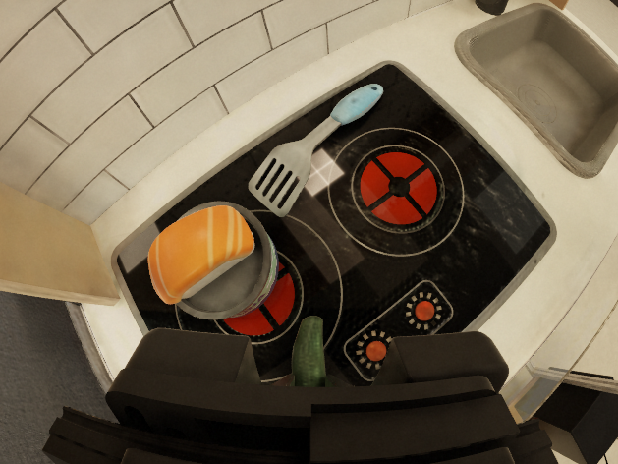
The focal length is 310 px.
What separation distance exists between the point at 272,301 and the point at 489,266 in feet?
0.454

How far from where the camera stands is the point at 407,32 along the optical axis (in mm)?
238

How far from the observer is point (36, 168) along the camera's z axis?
140 millimetres

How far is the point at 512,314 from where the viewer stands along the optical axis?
16.8cm

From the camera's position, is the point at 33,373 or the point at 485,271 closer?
the point at 485,271

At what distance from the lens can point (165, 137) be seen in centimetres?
20.4

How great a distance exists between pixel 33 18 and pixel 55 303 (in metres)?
0.380

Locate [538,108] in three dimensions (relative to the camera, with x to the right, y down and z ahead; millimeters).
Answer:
(273, -147, 279)

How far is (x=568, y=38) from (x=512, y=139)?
0.861 ft

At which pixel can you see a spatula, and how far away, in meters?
(301, 159), 0.188 meters

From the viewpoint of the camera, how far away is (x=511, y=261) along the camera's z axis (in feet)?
0.569

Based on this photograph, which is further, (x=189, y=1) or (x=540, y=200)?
(x=540, y=200)

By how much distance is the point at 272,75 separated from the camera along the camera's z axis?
0.724ft

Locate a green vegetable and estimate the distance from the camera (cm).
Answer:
(311,359), 14.8 cm

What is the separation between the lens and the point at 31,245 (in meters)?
0.131

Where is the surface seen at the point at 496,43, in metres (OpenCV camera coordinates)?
(0.207, -0.208, 0.256)

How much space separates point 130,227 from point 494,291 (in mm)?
259

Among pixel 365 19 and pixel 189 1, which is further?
pixel 365 19

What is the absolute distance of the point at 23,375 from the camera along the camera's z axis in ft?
0.671
